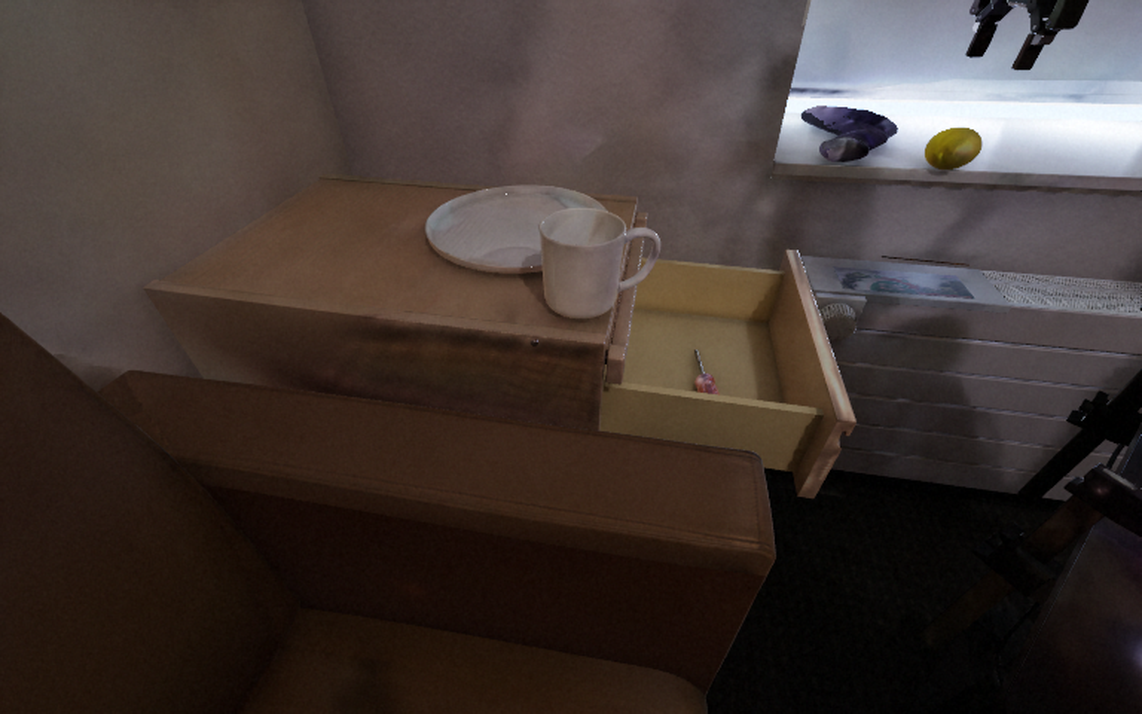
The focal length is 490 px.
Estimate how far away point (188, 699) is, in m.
0.456
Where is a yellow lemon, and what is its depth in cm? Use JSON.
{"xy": [967, 143], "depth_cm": 72.6}
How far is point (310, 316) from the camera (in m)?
0.566
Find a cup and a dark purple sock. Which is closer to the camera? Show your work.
Cup: at (573, 241), depth ≈ 56.4 cm
Dark purple sock: at (854, 134), depth ≈ 85.2 cm
Depths: 56.4 < 85.2
Answer: cup
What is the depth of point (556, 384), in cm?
56.2
